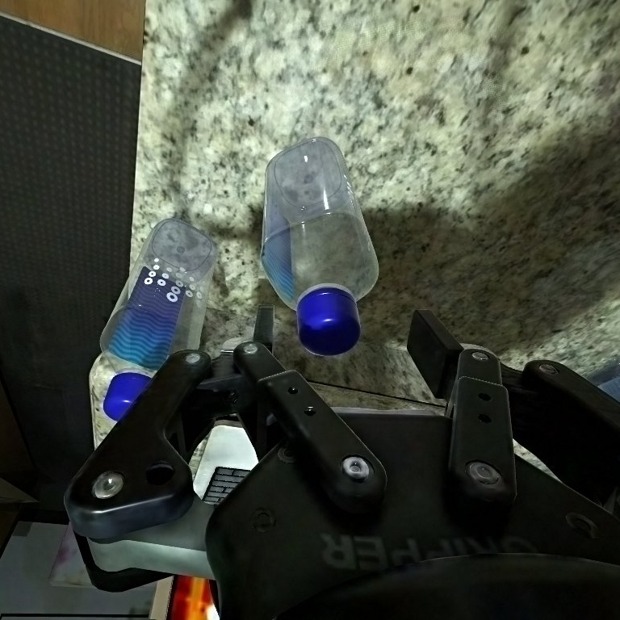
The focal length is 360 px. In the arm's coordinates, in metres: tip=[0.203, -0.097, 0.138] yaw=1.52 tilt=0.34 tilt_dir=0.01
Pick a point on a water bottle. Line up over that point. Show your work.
Water bottle: at (324, 200)
Spot straight below the gripper: (313, 169)
Error right in the picture: about -0.003 m
Error up in the picture: about 0.026 m (measured in the arm's xy plane; from this camera angle, the point appears below the landing spot)
Picture right, in the arm's axes = (cos(yaw), sin(yaw)) = (cos(1.52), sin(1.52)) = (0.051, 0.999)
Picture up, in the arm's axes = (-sin(yaw), cos(yaw)) = (-0.999, 0.051)
Move = error right * picture right + error up * picture up = -0.003 * (0.051, 0.999) + 0.026 * (-0.999, 0.051) = (-0.026, -0.002) m
Goal = tip + move = (0.203, -0.097) + (-0.026, -0.002) = (0.177, -0.099) m
Length of the move = sqrt((-0.026)^2 + (-0.002)^2) = 0.026 m
Lined up to begin with (within 0.02 m)? 0.026 >= 0.02, so no
